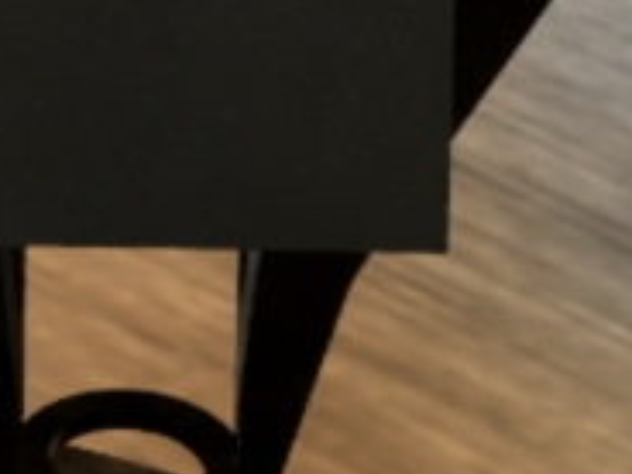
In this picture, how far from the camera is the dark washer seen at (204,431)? 518 mm
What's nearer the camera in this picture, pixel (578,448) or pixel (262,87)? Pixel (262,87)
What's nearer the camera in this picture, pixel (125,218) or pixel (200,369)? Pixel (125,218)
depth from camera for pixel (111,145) 377 mm
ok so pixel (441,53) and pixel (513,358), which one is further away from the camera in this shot Pixel (513,358)
